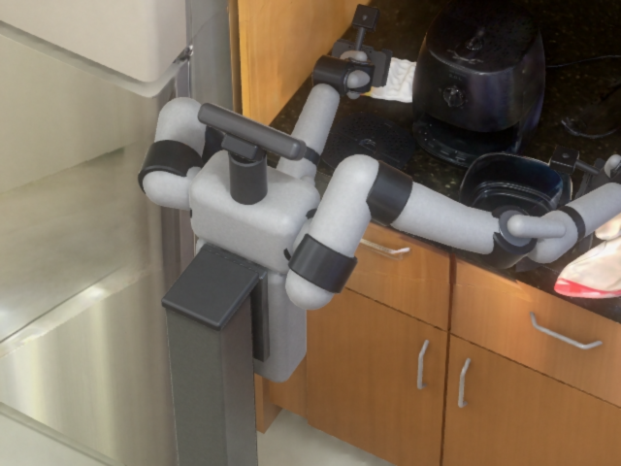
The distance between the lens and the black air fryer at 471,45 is 4.19 m.
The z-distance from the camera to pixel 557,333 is 4.29 m.
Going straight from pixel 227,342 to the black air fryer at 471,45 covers 0.78 m.
